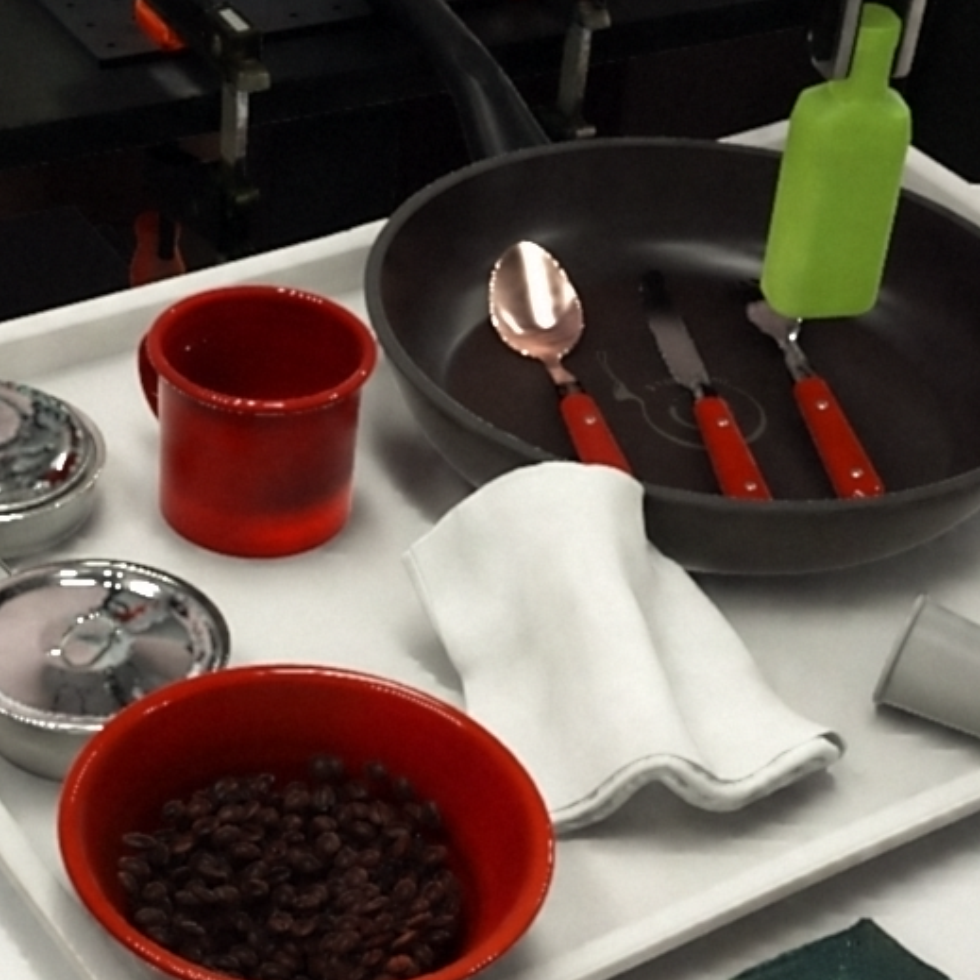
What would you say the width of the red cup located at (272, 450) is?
Roughly 8.0 cm.

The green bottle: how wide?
The green bottle: about 4.5 cm.

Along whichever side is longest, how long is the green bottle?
My estimate is 11.8 cm.

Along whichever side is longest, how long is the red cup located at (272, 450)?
It comes to about 11.5 cm.

